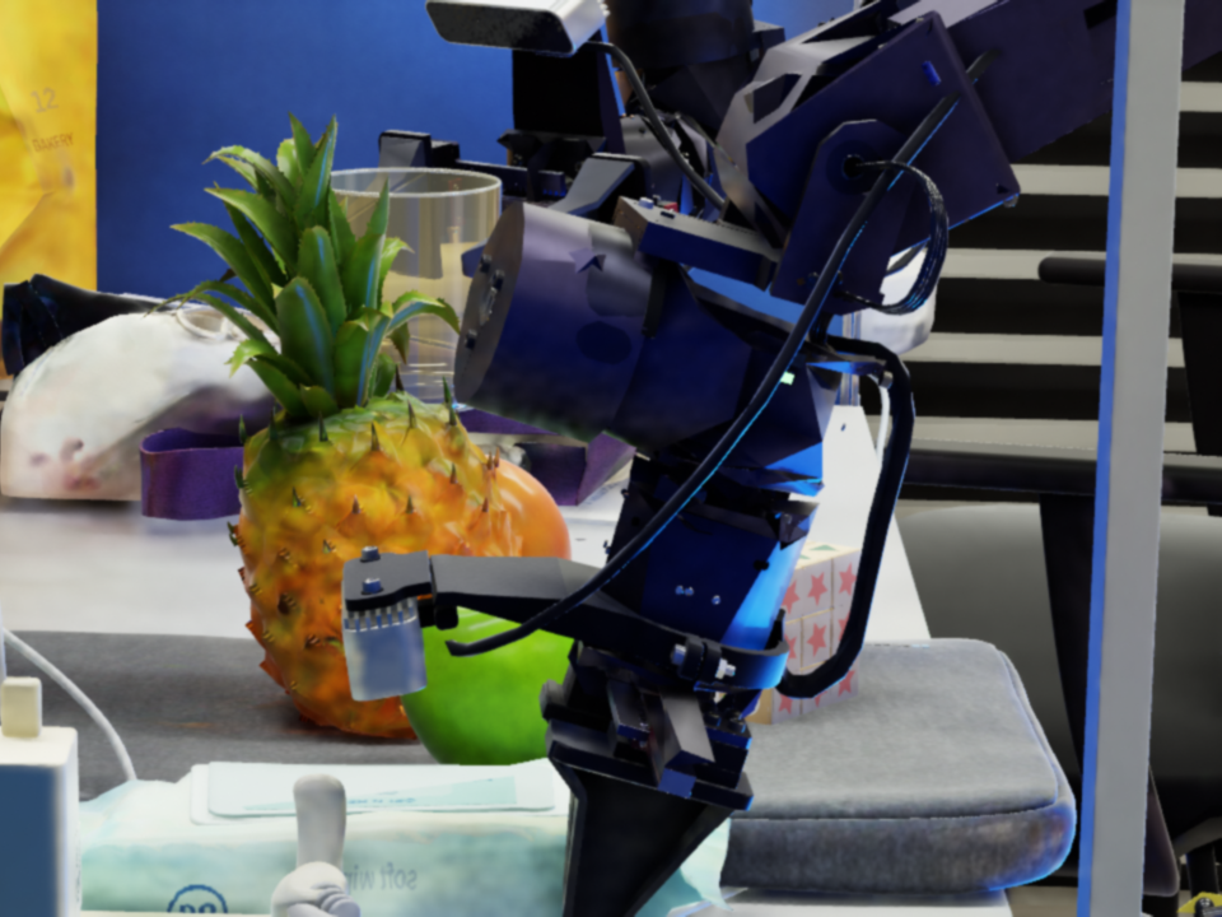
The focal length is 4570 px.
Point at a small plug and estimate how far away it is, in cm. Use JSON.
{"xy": [320, 827], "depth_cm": 137.6}
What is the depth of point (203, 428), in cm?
211.9
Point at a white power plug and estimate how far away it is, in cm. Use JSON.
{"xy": [325, 895], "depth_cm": 129.5}
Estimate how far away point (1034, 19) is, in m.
1.313
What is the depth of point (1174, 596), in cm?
324.1
